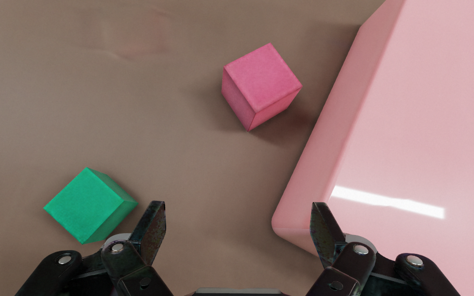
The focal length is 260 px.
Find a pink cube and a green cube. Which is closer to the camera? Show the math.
Pink cube: pixel (247, 82), depth ≈ 26.9 cm
Green cube: pixel (77, 202), depth ≈ 23.4 cm
Depths: 23.4 < 26.9
Closer: green cube
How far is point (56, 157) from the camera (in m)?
0.291
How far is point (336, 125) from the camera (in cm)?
25.8
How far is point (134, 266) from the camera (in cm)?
9.8
